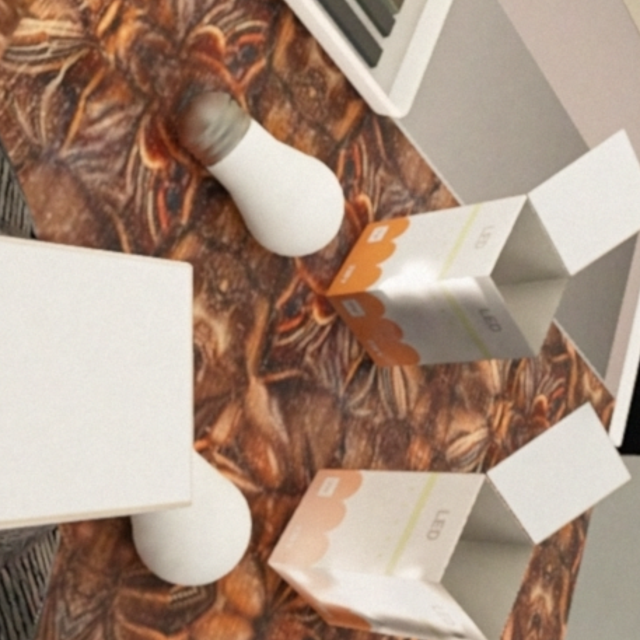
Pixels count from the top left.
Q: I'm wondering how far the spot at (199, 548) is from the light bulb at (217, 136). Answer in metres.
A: Around 0.151m
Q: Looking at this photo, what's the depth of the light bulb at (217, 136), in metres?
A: Around 0.358m
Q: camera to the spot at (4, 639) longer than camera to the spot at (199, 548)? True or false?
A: False
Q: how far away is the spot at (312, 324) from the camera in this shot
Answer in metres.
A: Around 0.419m
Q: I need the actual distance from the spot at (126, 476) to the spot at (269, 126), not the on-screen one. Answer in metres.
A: Around 0.259m
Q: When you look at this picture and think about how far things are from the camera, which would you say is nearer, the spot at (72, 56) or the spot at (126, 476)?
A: The spot at (126, 476)
